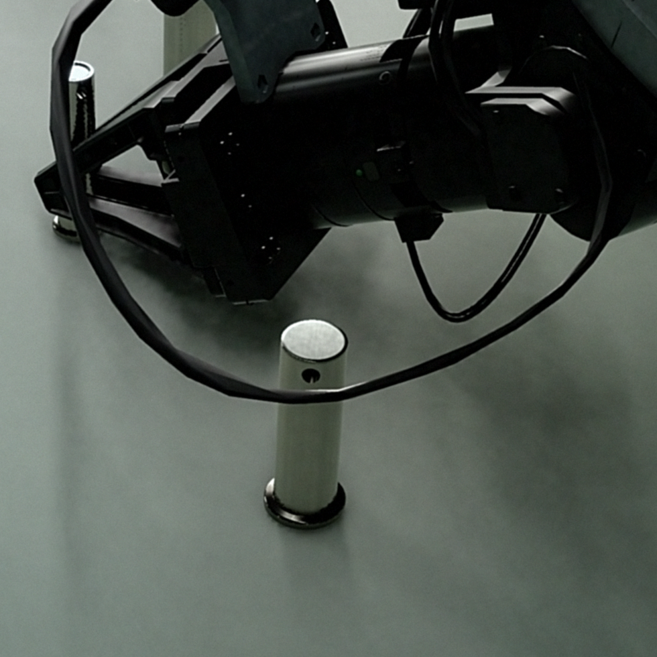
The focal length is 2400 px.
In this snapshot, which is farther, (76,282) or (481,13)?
(76,282)

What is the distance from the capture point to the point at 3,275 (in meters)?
0.829

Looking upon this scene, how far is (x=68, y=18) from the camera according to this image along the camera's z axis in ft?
2.367

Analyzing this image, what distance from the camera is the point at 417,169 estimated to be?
743 millimetres

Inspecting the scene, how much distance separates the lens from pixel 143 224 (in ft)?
2.681

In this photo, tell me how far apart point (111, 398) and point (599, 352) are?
166 mm

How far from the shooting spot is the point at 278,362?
800mm

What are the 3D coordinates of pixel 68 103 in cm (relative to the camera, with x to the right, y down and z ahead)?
(-7.5, -6.5, 69.2)

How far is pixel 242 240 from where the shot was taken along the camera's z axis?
0.760 meters

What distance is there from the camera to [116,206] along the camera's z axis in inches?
32.59

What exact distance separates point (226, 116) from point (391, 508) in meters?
0.134

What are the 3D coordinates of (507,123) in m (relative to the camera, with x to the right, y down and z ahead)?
(0.050, -0.057, 0.671)

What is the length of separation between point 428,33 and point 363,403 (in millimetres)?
237

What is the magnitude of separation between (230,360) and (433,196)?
0.097 meters

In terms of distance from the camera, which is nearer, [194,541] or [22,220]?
[194,541]

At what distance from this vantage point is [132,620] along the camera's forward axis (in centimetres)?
70.2

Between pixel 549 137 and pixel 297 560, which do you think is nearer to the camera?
pixel 549 137
